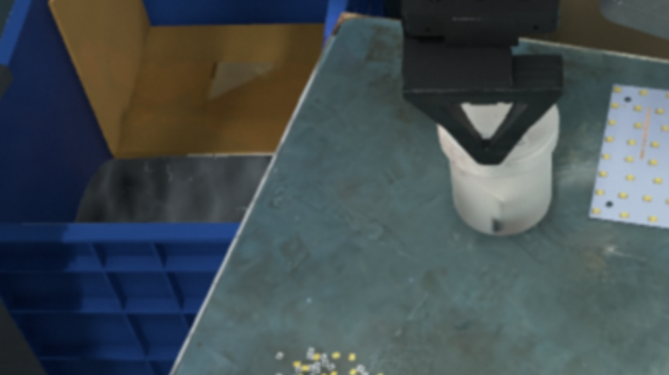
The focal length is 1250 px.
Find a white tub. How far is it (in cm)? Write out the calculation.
Location: (491, 215)
Edge pixels: (454, 199), (551, 193)
Size in the image = √((551 − 454)² + (199 − 193)²) = 97 px
Real size ≈ 5.3 cm
Distance from the camera = focal length × real size / size in the image = 1250 × 5.3 / 97 = 68.3 cm
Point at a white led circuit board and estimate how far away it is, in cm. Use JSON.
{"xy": [630, 170], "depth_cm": 70.3}
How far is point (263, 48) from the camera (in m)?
1.385
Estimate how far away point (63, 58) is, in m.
1.184
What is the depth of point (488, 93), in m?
0.524
